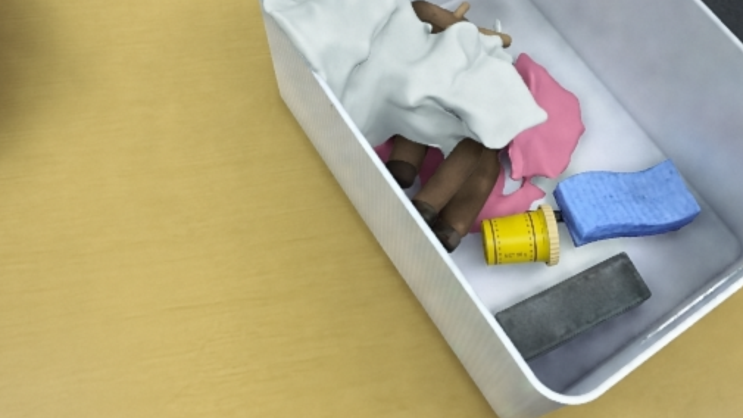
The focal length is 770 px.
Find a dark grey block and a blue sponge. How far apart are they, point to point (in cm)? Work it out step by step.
Dark grey block: pixel (584, 289), depth ≈ 60.5 cm
Blue sponge: pixel (581, 197), depth ≈ 65.3 cm
Difference in the image plane ≈ 6.9 cm
Depth difference = 65.3 - 60.5 = 4.8 cm
Straight-line distance = √(difference in the image plane² + depth difference²) = √(6.9² + 4.8²) = 8.4 cm
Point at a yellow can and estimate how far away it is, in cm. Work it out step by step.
Pixel: (518, 236)
Edge pixels: (482, 240), (548, 234)
Size in the image = √((548 - 482)² + (240 - 234)²) = 66 px
Physical size ≈ 5.7 cm
Distance = focal length · physical size / size in the image = 770 · 5.7 / 66 = 66.5 cm
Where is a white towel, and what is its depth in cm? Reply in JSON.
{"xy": [384, 74], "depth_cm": 57.0}
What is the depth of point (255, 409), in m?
0.562
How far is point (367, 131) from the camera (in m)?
0.603
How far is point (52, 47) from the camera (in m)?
0.682
